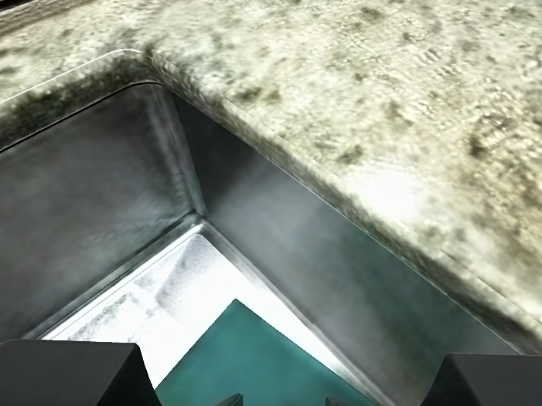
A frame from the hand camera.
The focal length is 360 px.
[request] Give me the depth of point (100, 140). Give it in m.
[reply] 0.195 m.
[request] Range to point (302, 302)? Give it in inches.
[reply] 9.2 in.
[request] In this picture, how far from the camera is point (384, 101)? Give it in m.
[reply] 0.146 m.
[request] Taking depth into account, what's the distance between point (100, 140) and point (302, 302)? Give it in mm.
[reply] 153 mm.
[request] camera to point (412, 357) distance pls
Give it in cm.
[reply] 16.6 cm.
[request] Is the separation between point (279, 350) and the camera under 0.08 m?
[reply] No.
